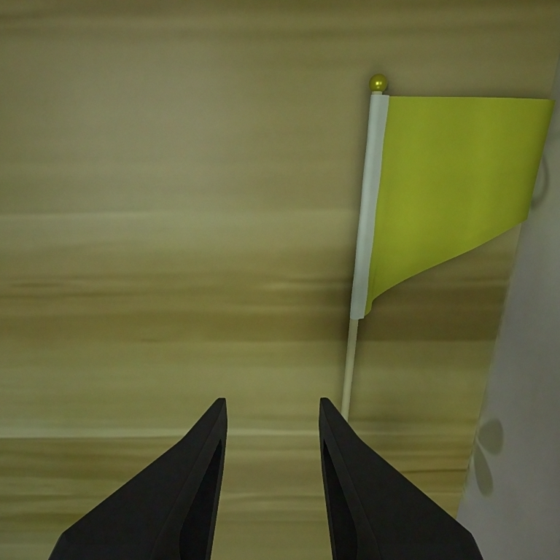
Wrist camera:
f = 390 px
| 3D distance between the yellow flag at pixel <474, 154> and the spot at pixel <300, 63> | 4.3 inches |
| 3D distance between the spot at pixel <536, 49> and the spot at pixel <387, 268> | 5.4 inches |
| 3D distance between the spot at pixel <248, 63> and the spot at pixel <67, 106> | 4.0 inches |
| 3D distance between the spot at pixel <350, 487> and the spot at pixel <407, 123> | 7.5 inches |
